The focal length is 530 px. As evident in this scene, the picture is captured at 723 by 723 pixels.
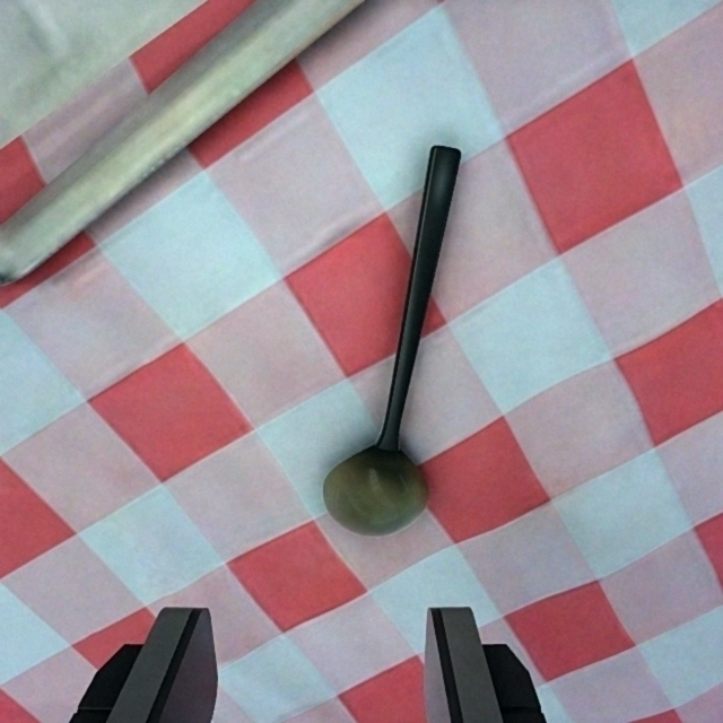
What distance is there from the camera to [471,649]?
78 mm

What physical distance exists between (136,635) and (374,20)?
237 millimetres

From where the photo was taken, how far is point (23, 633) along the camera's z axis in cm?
21.6

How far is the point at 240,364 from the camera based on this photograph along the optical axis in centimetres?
18.2

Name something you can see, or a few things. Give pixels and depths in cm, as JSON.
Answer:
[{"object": "spoon", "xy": [393, 486], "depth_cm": 17.8}, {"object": "rectangular tray", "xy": [121, 171], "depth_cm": 14.8}]

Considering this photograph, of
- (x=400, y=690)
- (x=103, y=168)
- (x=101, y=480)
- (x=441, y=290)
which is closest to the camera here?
(x=103, y=168)

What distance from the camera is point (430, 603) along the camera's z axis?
215 millimetres

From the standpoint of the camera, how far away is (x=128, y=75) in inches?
5.98

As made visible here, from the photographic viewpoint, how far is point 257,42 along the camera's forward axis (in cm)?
13.8

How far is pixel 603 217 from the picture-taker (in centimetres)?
16.5

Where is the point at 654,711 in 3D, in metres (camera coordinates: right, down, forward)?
(0.126, 0.150, 0.229)

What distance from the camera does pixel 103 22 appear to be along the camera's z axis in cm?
14.9

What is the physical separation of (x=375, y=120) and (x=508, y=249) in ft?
0.18

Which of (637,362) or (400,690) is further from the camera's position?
(400,690)

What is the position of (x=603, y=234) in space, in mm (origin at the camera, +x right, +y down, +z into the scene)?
(76, -40, 167)

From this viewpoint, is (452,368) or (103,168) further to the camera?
(452,368)

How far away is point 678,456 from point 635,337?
0.05 meters

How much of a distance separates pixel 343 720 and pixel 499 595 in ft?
0.30
